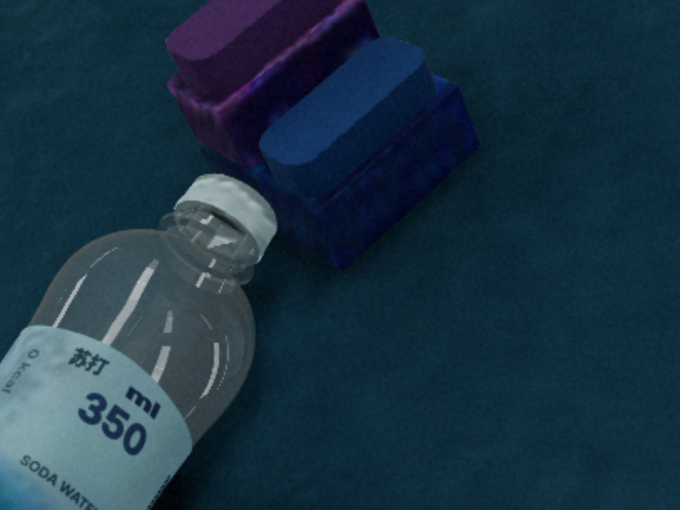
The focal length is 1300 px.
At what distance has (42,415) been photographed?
31.8 cm

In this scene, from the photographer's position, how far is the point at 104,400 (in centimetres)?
32.2

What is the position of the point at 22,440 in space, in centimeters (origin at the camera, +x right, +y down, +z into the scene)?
(-7.8, 4.5, 31.4)

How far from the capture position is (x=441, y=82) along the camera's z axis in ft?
1.323

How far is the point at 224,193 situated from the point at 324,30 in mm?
66

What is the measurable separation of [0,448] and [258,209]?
10.6 cm

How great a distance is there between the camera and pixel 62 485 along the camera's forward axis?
312mm

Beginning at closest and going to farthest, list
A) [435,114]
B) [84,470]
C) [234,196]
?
[84,470] < [234,196] < [435,114]

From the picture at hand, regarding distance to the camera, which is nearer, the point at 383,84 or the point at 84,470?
the point at 84,470

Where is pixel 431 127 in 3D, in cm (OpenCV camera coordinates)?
(2.8, -3.9, 39.9)

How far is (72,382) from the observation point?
0.323 metres

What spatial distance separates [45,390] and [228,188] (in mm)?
86

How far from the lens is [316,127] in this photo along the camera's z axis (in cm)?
38.6

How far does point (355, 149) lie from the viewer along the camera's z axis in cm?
38.6

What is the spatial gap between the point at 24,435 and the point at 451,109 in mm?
168

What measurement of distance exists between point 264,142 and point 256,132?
0.037ft

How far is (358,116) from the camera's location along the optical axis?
383mm

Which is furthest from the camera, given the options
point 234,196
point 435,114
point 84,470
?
point 435,114

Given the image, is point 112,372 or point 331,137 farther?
point 331,137

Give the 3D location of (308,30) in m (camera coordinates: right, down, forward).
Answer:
(-0.010, -0.069, 0.400)

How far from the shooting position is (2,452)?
312 millimetres

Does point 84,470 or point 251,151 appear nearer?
point 84,470

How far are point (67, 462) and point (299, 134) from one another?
0.412ft
